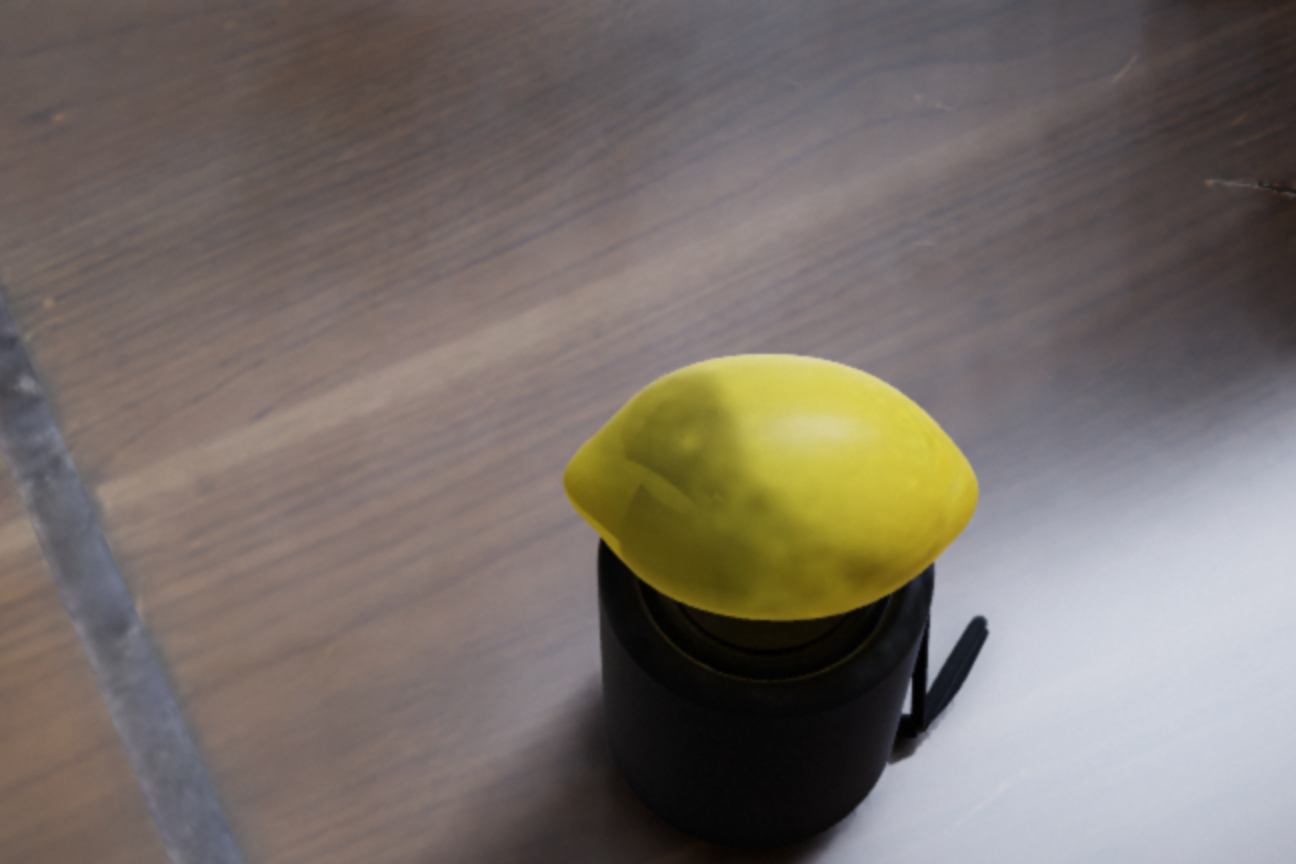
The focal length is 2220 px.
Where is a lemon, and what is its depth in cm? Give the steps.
Location: (743, 493)
Edge pixels: (663, 376), (883, 596)
Size in pixels = √((883 − 663)² + (596 − 376)²) = 311 px
Physical size ≈ 6.9 cm
Depth = focal length × physical size ÷ size in pixels = 2220 × 6.9 ÷ 311 = 49.3 cm
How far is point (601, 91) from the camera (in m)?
0.714
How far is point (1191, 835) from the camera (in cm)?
59.9
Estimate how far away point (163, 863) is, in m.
0.607
